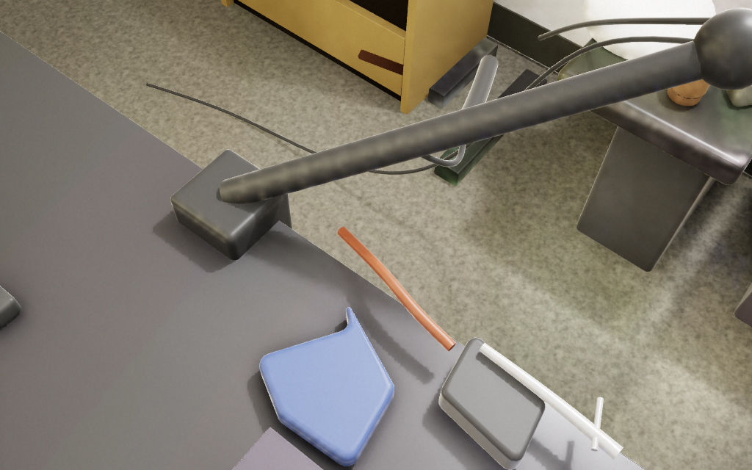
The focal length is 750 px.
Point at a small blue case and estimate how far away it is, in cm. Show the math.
Position in the image: (319, 385)
Opposite edges: (302, 342), (364, 449)
Span in pixels = √((364 - 302)² + (449 - 342)²) = 124 px
True span ≈ 10.1 cm
Depth = focal length · true span / span in pixels = 750 · 10.1 / 124 = 61.1 cm
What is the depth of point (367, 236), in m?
1.587
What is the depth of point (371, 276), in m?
1.532
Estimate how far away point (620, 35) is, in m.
1.242
